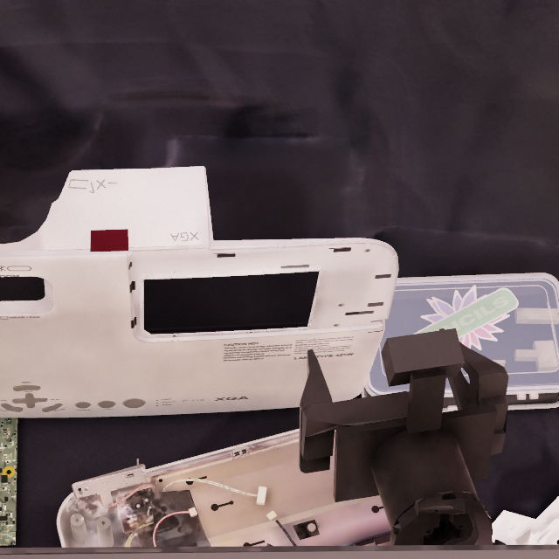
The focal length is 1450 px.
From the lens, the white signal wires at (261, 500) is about 107.1 cm away.
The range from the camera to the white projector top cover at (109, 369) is 108.3 cm.
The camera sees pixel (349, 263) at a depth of 99.1 cm.
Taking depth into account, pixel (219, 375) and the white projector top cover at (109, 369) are 8.4 cm apart.
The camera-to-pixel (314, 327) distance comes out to 106.1 cm.
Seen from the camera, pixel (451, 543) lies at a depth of 83.4 cm.
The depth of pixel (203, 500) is 107.7 cm.
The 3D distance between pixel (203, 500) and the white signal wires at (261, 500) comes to 4.4 cm.
